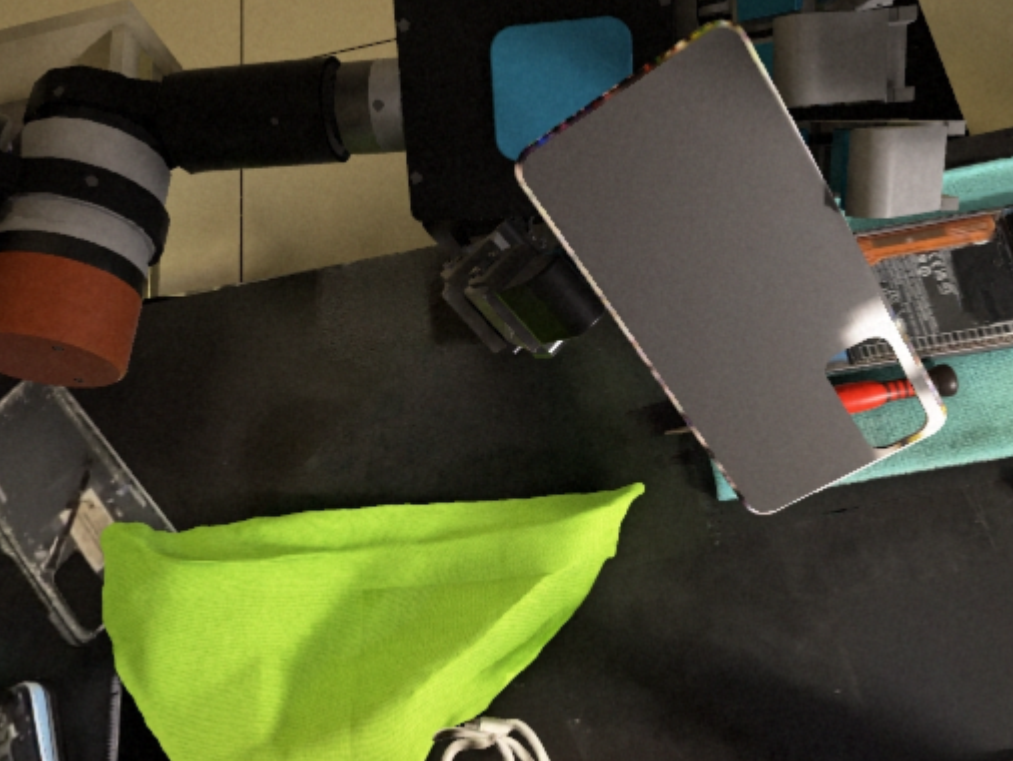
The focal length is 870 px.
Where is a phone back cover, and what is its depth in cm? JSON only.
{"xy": [697, 231], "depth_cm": 25.6}
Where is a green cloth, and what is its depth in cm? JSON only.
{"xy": [319, 659], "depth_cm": 42.1}
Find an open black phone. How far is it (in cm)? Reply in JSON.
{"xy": [953, 263], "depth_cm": 42.1}
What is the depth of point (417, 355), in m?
0.472
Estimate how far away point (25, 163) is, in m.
0.367
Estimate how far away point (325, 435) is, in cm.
46.6
